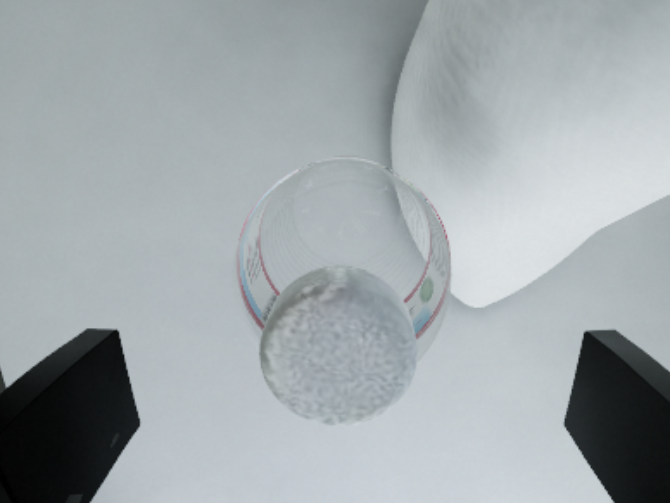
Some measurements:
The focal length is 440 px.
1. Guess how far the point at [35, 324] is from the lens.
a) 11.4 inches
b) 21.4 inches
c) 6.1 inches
a
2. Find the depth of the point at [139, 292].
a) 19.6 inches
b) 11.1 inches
b
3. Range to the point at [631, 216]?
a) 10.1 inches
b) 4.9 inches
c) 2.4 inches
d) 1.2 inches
a
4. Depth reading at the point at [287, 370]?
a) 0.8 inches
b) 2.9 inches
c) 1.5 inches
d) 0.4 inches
b
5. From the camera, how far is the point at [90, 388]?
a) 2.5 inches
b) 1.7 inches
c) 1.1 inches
a
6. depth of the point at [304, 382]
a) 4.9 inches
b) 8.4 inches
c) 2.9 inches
c
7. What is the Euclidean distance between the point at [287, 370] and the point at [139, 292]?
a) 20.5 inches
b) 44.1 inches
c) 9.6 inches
c
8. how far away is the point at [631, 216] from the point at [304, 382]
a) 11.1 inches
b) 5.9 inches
a
